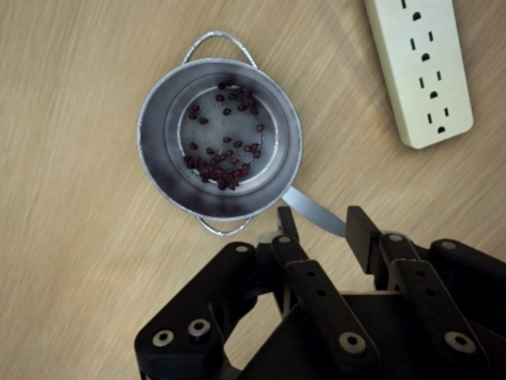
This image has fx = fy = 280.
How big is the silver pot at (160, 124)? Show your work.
Physical span ≈ 12.3 cm
Edges: (161, 78), (280, 197)
Span in pixels = √((280 − 161)² + (197 − 78)²) = 168 px
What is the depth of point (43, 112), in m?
0.27
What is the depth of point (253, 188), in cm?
27.0
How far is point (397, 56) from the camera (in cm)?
21.5
